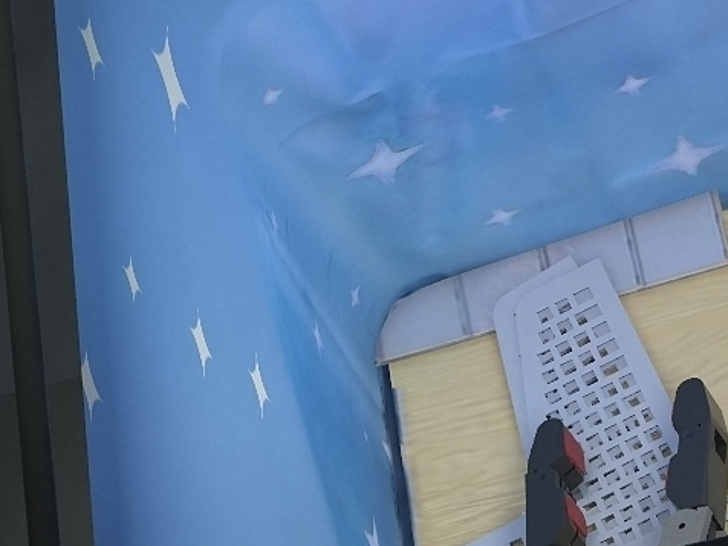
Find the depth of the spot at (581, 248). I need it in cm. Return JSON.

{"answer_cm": 340}

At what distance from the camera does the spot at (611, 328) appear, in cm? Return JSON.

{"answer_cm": 335}

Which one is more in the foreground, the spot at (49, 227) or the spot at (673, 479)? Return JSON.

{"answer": "spot at (673, 479)"}

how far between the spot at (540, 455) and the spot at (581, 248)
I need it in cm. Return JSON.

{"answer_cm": 23}

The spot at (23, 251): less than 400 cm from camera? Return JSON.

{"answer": true}

